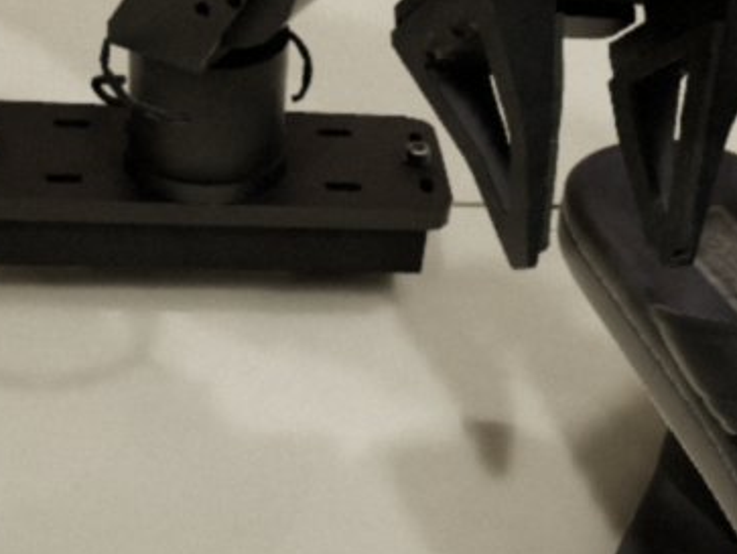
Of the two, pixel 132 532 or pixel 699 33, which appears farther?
pixel 132 532

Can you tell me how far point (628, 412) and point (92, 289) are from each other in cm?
22.4

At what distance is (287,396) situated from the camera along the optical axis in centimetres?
51.9

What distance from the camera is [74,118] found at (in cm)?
56.3

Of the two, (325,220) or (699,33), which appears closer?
(699,33)

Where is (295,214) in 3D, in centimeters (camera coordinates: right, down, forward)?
(-2.9, -2.5, 53.2)

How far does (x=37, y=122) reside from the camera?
1.829 feet

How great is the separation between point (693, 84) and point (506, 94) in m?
0.056

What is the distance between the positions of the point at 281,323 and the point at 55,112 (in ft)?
0.428

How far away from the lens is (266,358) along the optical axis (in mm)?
535

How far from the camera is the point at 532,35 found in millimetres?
335

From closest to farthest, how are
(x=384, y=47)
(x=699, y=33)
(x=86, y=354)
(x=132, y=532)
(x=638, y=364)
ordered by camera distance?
(x=699, y=33)
(x=638, y=364)
(x=132, y=532)
(x=86, y=354)
(x=384, y=47)

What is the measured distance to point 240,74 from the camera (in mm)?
497

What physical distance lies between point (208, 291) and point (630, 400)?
180 millimetres

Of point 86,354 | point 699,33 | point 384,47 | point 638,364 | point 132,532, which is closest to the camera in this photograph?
point 699,33

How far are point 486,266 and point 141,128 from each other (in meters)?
0.168

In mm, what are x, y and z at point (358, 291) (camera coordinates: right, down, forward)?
(-4, 6, 574)

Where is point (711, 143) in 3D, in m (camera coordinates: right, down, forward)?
(0.093, -0.036, 0.360)

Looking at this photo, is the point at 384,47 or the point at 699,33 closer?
the point at 699,33

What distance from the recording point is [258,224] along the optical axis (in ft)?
1.749

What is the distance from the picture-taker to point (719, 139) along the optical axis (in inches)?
14.18

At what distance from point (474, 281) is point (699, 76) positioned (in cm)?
24.0

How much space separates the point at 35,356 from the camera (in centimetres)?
52.2
